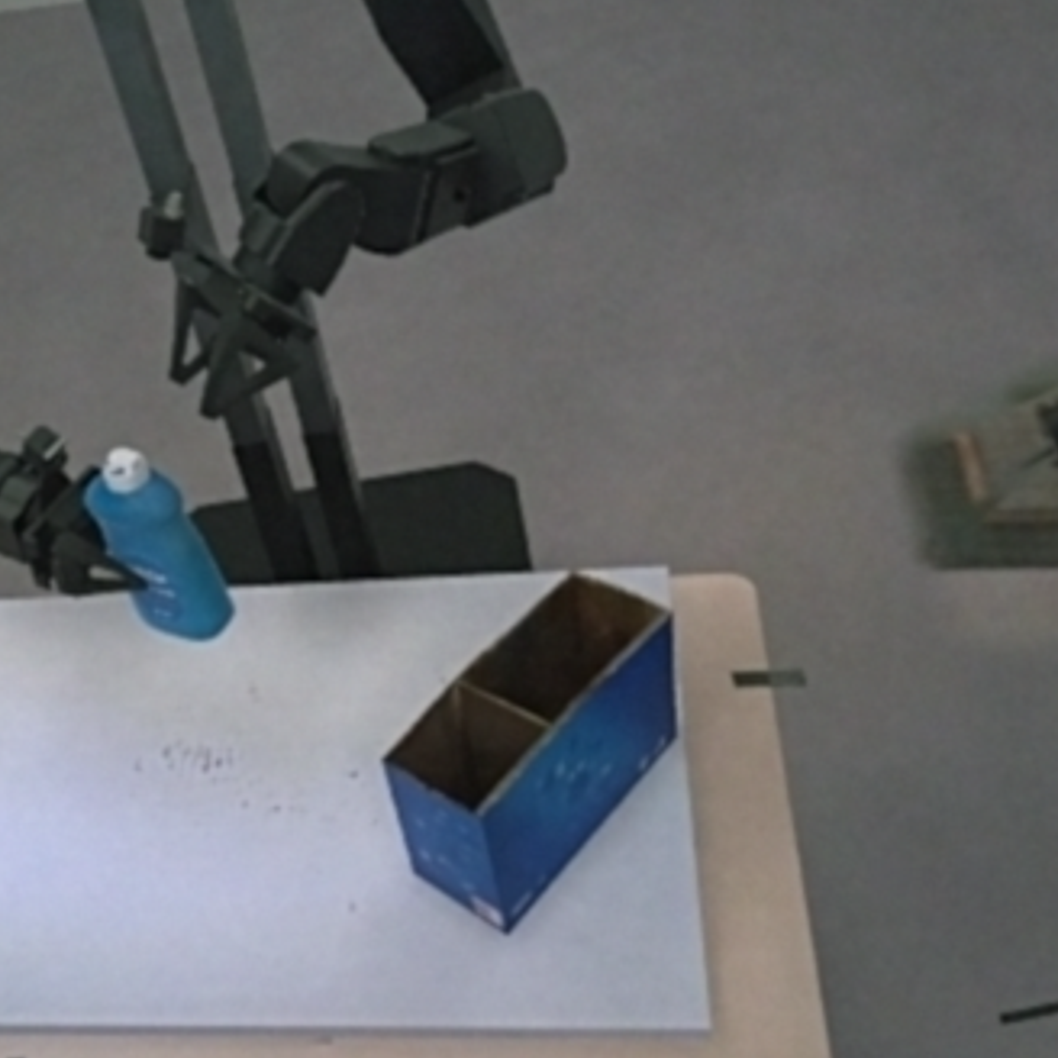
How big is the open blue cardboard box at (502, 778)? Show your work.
Physical span ≈ 29.7 cm
Edge pixels: (419, 877), (654, 602)
Span in the image = √((654 − 419)² + (877 − 602)²) = 362 px
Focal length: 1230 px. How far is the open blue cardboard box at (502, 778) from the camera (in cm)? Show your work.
Depth = focal length × physical span ÷ span in the image = 1230 × 29.7 ÷ 362 = 100.9 cm
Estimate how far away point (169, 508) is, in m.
0.965
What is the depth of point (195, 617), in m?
1.043
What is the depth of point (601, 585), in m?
1.022
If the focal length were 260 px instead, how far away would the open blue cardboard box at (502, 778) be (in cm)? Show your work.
Depth = focal length × physical span ÷ span in the image = 260 × 29.7 ÷ 362 = 21.3 cm
